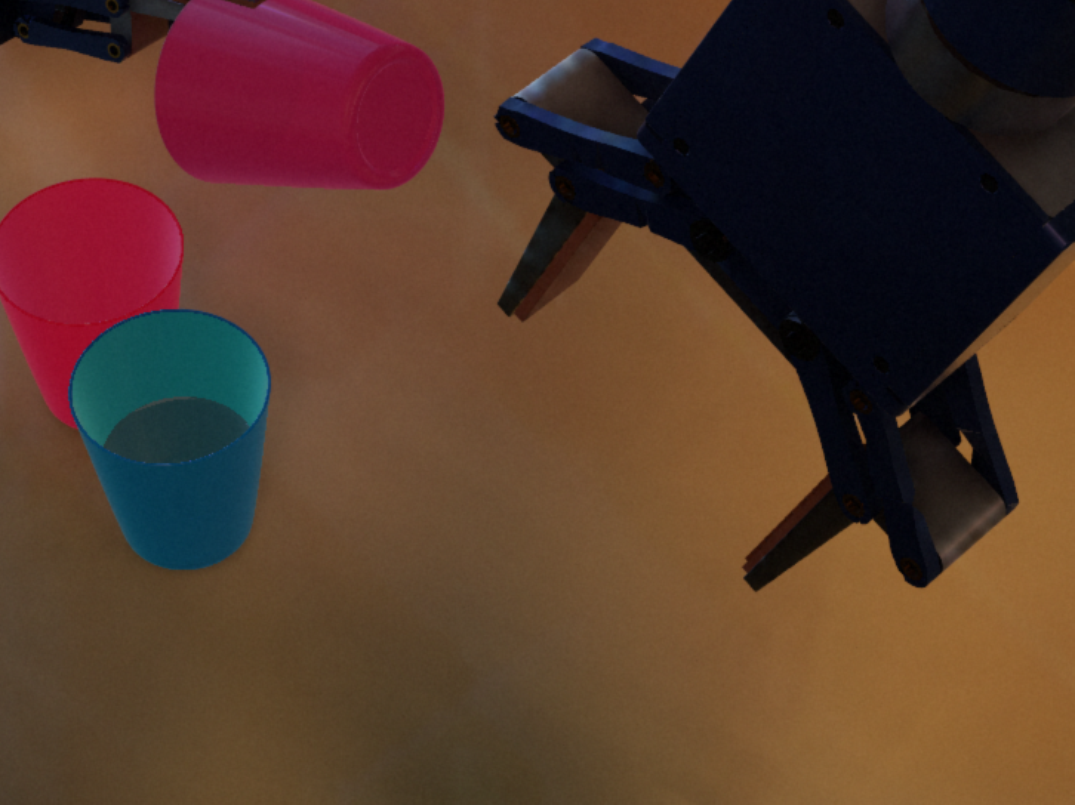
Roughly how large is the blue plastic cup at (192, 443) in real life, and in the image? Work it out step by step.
Real size ~ 10.0 cm
Opposite edges: (139, 315), (236, 548)
Size in pixels = sqrt((236 - 139)**2 + (548 - 315)**2) = 252 px
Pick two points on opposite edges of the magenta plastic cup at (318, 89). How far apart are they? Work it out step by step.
Real size ~ 10.5 cm
Opposite edges: (155, 81), (443, 96)
Size in pixels = sqrt((443 - 155)**2 + (96 - 81)**2) = 288 px
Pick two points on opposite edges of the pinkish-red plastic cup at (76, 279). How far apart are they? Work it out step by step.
Real size ~ 8.1 cm
Opposite edges: (20, 346), (150, 192)
Size in pixels = sqrt((150 - 20)**2 + (346 - 192)**2) = 202 px
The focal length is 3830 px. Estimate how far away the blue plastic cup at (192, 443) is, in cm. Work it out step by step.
Depth = focal length * real size / size in pixels = 3830 * 10.0 / 252 = 152.0 cm
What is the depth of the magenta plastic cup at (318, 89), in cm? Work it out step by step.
Depth = focal length * real size / size in pixels = 3830 * 10.5 / 288 = 139.6 cm
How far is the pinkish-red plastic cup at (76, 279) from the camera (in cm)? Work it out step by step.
Depth = focal length * real size / size in pixels = 3830 * 8.1 / 202 = 153.6 cm
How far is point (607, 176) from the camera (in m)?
0.834
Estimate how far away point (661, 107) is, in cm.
79.3
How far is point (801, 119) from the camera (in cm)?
76.1
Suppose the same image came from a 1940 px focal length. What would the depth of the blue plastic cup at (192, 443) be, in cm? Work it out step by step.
Depth = focal length * real size / size in pixels = 1940 * 10.0 / 252 = 77.0 cm
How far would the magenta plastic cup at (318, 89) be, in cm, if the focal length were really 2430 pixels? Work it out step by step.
Depth = focal length * real size / size in pixels = 2430 * 10.5 / 288 = 88.6 cm
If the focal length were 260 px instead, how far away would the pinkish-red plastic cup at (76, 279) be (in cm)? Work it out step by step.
Depth = focal length * real size / size in pixels = 260 * 8.1 / 202 = 10.4 cm
